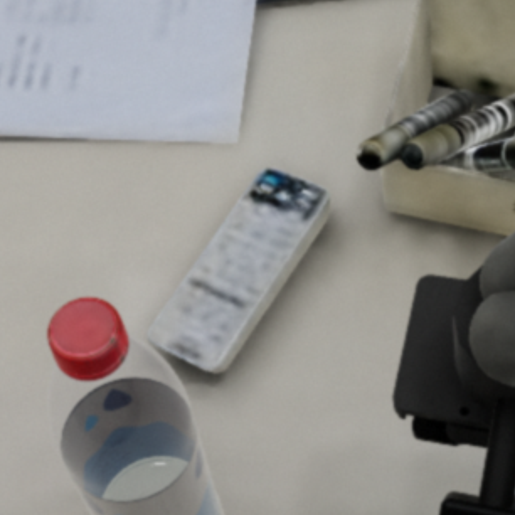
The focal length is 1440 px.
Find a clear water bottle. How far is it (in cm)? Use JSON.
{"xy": [160, 467], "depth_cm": 64.2}
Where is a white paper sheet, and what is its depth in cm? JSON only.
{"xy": [130, 39], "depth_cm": 96.0}
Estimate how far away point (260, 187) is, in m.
0.86
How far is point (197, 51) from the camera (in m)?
0.94
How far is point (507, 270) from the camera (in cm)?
56.1
